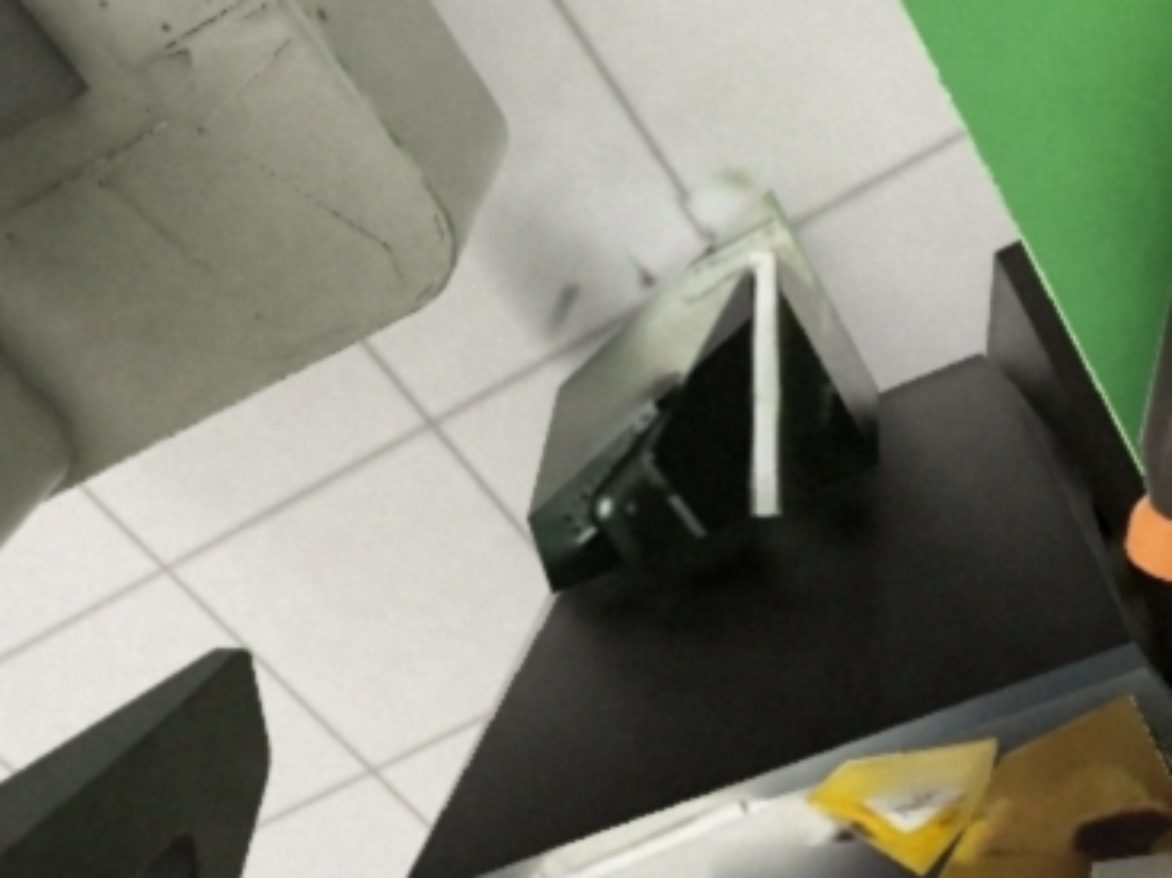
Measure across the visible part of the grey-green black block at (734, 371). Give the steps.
True size ≈ 25.2 cm
Opposite edges: (540, 469), (840, 319)
Size in pixels = √((840 - 540)² + (469 - 319)²) = 335 px
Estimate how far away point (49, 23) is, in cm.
61.5
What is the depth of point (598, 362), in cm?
96.2
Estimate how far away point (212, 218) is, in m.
0.661
